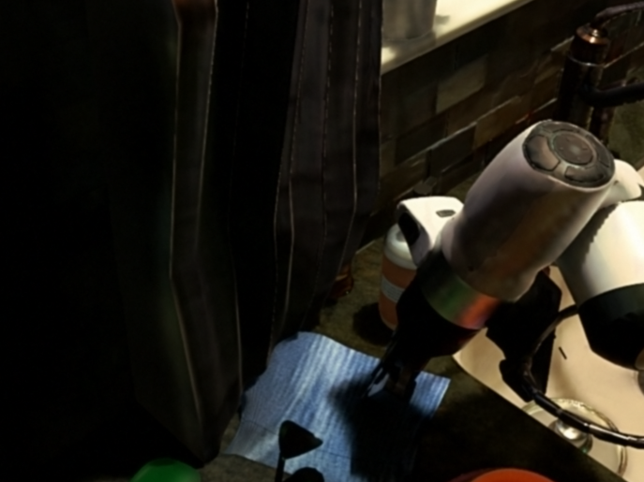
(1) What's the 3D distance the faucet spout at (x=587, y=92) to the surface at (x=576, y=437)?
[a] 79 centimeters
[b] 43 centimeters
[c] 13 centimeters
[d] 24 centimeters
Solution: b
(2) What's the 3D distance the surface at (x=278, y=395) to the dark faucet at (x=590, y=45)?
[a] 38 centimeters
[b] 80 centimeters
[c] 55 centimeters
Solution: c
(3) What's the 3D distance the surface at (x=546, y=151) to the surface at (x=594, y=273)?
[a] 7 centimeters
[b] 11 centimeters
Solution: b
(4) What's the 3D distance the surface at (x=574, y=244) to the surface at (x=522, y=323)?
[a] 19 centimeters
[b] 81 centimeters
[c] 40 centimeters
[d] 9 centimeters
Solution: d
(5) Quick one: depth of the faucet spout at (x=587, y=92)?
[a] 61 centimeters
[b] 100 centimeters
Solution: b
